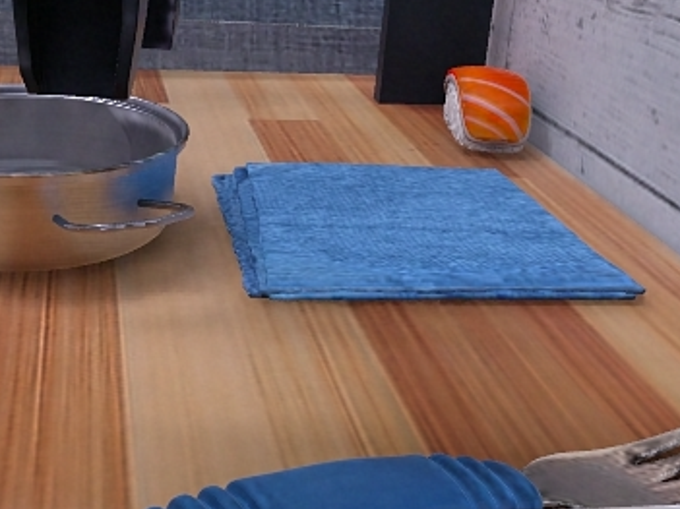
Operator: how far apart the blue cloth at column 287, row 211 and the toy salmon sushi at column 491, row 107
[cm] Leave out the unit.
Robot: 12.9
Operator: What's the distance from my viewpoint to the blue cloth at column 287, row 211? [cm] Leave out the unit.
Robot: 33.5
Operator: What's the range from the camera to the toy salmon sushi at column 491, row 107? [cm] Leave out the unit.
Robot: 43.1
Operator: How far off is the silver metal pot at column 10, row 190 from whoever took this picture? [cm] Leave out the unit.
Robot: 27.4
Operator: Estimate the distance between the camera and the point at column 70, row 186. [cm] Leave out the unit.
Robot: 28.0
Operator: Identify whichever of the point at column 95, row 227 and the point at column 593, row 506 lies farther from the camera.
Robot: point at column 95, row 227
Operator: Compute the depth of the point at column 30, row 163 in camera coordinates. [cm] Leave out the unit.
Robot: 36.2
